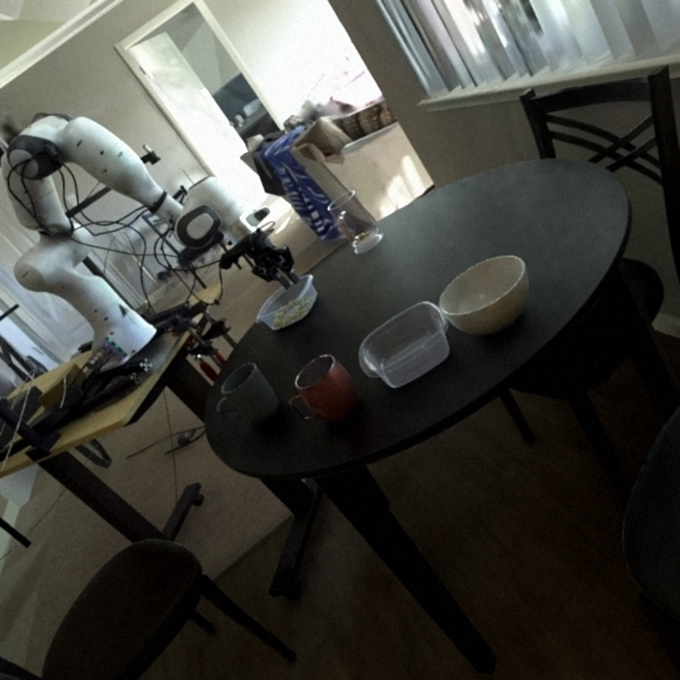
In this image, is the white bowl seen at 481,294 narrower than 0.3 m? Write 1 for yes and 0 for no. 1
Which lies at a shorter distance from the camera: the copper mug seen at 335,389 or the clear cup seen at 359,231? The copper mug.
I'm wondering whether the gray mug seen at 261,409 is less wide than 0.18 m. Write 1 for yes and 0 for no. 1
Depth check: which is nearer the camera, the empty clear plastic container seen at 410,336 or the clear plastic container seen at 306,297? It looks like the empty clear plastic container is nearer.
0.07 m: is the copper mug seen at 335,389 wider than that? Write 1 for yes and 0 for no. 1
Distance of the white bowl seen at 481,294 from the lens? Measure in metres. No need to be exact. The white bowl seen at 481,294 sits about 1.1 m away.
